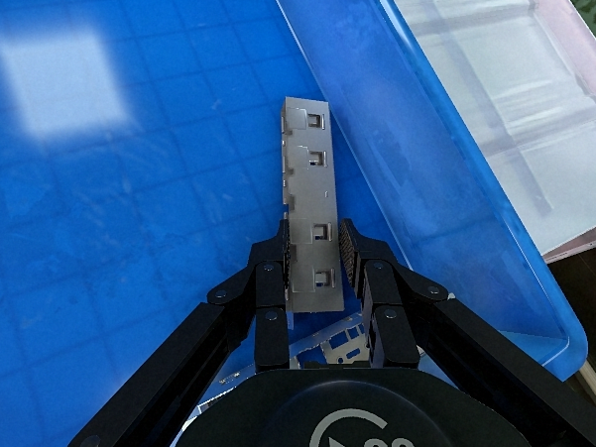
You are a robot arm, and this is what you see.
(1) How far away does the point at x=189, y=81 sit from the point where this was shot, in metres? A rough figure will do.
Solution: 0.20 meters
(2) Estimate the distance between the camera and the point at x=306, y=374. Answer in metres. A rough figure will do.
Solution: 0.08 meters
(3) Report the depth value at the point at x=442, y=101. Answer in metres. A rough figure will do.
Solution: 0.14 meters
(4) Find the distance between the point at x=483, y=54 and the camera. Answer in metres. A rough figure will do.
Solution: 0.28 meters
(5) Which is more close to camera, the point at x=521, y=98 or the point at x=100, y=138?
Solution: The point at x=100, y=138
